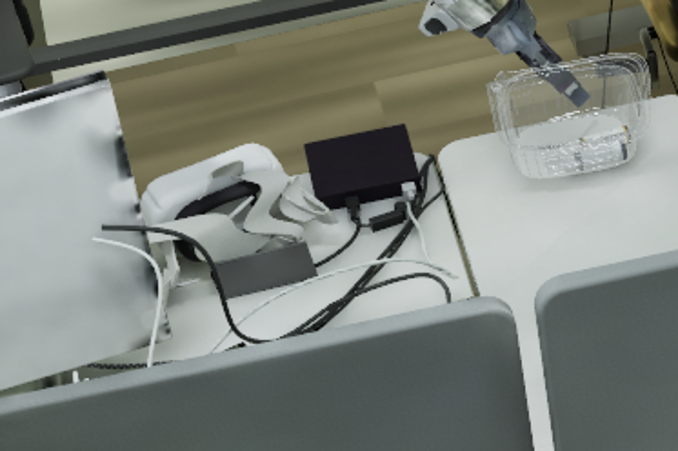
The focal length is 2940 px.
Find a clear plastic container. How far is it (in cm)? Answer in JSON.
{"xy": [578, 117], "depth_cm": 349.3}
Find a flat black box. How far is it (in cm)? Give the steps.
Position in the image: (342, 171)
Edges: (312, 184), (416, 163)
Apparent size = sqrt((416 - 312)**2 + (184 - 163)**2) = 106 px
Physical size ~ 13.0 cm
Depth = focal length * physical size / apparent size = 2940 * 13.0 / 106 = 360.6 cm
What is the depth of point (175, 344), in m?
3.476
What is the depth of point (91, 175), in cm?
317.2
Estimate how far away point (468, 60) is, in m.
5.084
